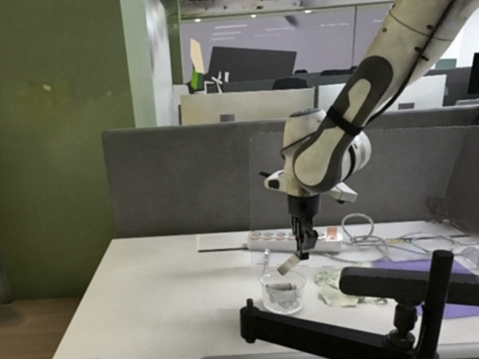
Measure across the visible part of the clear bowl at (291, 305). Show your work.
True size ≈ 10.3 cm
Edges: (262, 291), (303, 293)
Apparent size = sqrt((303 - 262)^2 + (293 - 291)^2) = 41 px
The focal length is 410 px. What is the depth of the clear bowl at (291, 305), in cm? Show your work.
Distance from the camera = focal length * true size / apparent size = 410 * 10.3 / 41 = 103.0 cm
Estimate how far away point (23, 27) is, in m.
2.066
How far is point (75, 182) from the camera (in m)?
2.357
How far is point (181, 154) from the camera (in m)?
1.505
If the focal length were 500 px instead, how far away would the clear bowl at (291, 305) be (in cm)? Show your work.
Distance from the camera = focal length * true size / apparent size = 500 * 10.3 / 41 = 125.6 cm
